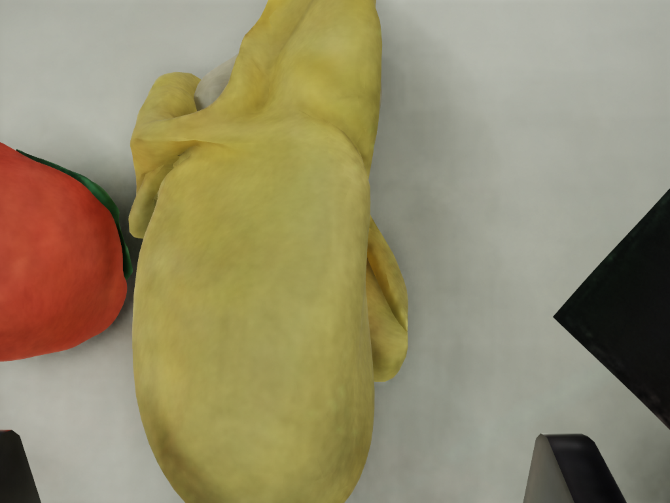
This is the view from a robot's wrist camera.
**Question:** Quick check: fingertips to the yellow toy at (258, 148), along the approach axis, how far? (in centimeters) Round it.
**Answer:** The yellow toy at (258, 148) is 4 cm ahead.

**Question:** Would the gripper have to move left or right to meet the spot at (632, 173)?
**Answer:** Pretty sure it's right.

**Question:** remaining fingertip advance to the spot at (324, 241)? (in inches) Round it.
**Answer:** Something like 1 in.

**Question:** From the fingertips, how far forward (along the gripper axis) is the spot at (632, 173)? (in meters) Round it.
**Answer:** 0.10 m along the approach axis.

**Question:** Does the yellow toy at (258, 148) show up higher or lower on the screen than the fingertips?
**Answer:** In the photo, the yellow toy at (258, 148) appears higher than the fingertips.

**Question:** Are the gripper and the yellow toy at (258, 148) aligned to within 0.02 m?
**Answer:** No.

